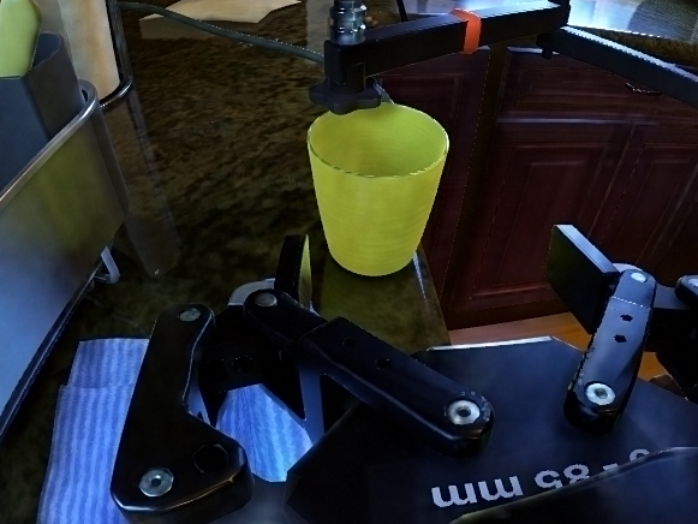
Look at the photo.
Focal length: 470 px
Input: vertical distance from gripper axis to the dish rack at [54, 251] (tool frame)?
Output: 12 mm down
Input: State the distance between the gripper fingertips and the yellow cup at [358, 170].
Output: approx. 139 mm
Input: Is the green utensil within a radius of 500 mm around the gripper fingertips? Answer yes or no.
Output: yes
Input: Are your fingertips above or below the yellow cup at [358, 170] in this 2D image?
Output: below
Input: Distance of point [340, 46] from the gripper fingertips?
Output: approx. 128 mm
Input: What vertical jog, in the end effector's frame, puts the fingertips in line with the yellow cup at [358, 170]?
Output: 15 mm down
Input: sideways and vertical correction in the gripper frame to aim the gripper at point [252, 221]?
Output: 91 mm left, 52 mm down
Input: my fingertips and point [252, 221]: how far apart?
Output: approx. 179 mm
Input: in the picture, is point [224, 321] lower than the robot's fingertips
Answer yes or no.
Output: yes
